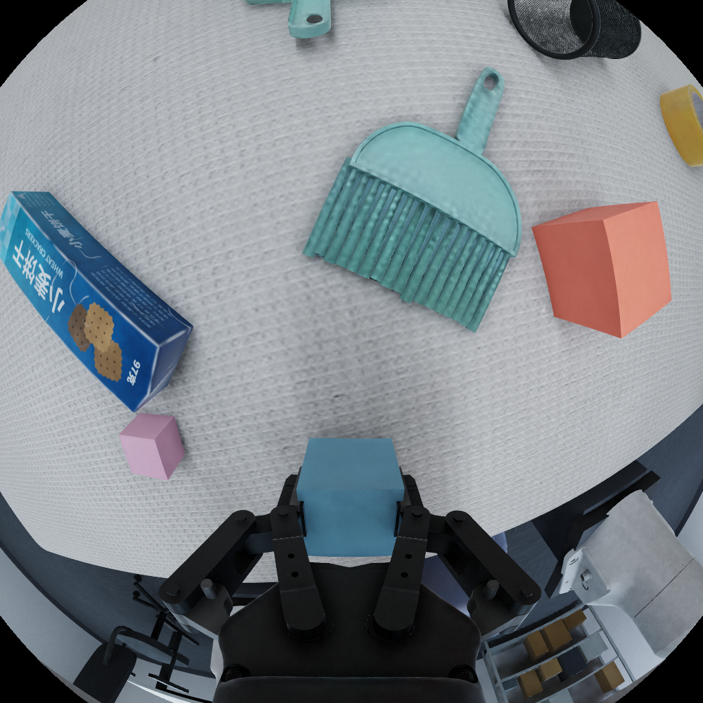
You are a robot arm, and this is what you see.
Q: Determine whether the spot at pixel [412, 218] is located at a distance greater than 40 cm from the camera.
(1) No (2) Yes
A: 1
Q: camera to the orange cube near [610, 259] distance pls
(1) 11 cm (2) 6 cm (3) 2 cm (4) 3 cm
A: 1
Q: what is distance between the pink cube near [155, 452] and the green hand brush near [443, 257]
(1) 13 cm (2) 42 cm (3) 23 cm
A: 3
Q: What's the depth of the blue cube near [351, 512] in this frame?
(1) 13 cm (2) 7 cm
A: 1
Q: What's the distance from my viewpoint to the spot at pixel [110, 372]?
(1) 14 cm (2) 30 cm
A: 1
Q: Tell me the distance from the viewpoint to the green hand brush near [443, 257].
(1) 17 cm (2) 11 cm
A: 1
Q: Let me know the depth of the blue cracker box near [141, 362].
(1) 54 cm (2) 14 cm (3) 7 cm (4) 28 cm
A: 2
